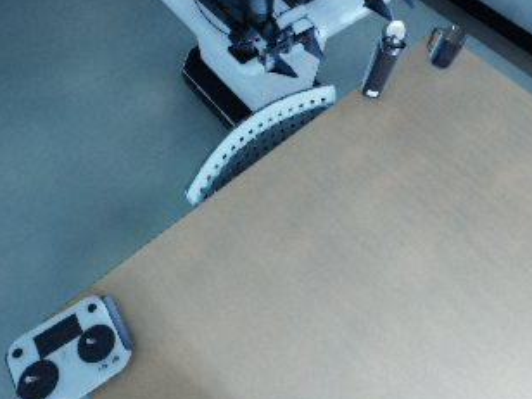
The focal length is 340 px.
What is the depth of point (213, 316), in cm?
68.1
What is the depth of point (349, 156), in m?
0.881
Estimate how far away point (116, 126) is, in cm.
171.4
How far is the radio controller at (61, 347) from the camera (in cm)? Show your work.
Physical span ≈ 14.6 cm
Endpoints: (46, 321), (88, 392)
Apparent span = √((88 − 46)² + (392 − 321)²) = 82 px
Depth = focal length × physical span ÷ apparent span = 340 × 14.6 ÷ 82 = 60.5 cm
